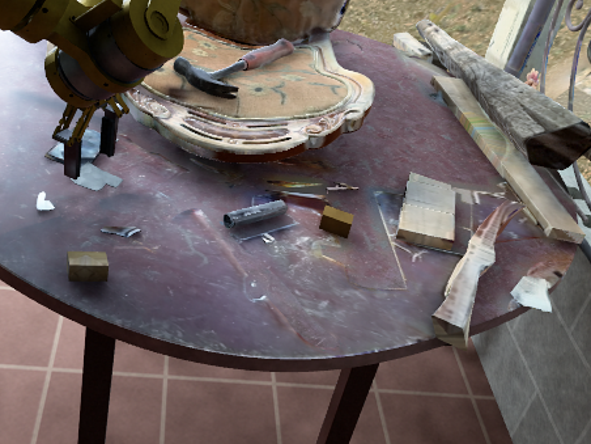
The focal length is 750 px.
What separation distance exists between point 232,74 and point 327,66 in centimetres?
22.7

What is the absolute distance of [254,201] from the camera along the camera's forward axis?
1.263m

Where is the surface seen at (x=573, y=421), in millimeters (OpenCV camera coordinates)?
(653, 467, 1752)

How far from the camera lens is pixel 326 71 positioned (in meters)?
1.548

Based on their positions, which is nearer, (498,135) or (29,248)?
(29,248)

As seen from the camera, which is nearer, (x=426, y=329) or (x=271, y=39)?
(x=426, y=329)

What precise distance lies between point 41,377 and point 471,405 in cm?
114.8

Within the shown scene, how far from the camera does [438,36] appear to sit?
2121 millimetres

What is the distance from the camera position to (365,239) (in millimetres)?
1240

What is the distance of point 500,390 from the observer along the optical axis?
6.929 ft

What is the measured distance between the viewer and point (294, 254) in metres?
1.166

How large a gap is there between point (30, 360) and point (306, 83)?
3.374ft

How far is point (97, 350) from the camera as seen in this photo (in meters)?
1.419

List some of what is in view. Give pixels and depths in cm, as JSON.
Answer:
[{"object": "long wooden slat", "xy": [515, 174], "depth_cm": 148.3}, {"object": "curved furniture leg", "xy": [454, 325], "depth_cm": 105.2}, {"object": "weathered grey wooden beam", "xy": [539, 113], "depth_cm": 144.7}, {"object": "small tan wooden block", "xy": [84, 262], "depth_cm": 100.7}, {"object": "short wooden slat", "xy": [426, 195], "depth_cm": 135.4}, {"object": "grey half-round strip", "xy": [229, 223], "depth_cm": 118.6}]

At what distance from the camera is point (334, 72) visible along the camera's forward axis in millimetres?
1537

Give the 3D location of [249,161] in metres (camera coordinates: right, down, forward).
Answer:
(-0.079, -0.102, 1.276)

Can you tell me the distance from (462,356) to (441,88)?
0.873 meters

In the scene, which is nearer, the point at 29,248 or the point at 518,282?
the point at 29,248
